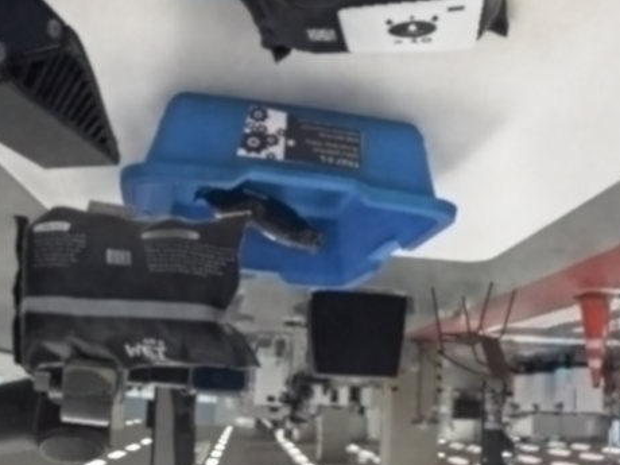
The camera is separated from the black packet near column 297, row 227 by 592mm.
The distance from the camera to pixel column 194, row 345 is 279mm.
The picture puts pixel column 239, row 86 at a depth of 423mm.
Given pixel column 604, row 50 and pixel column 298, row 82, the farther one from the lens is pixel column 298, row 82.
For pixel column 398, row 7 versus pixel column 138, row 212, the deeper object is pixel column 138, row 212.
Pixel column 219, row 140 lies at roughly 409mm from the camera.
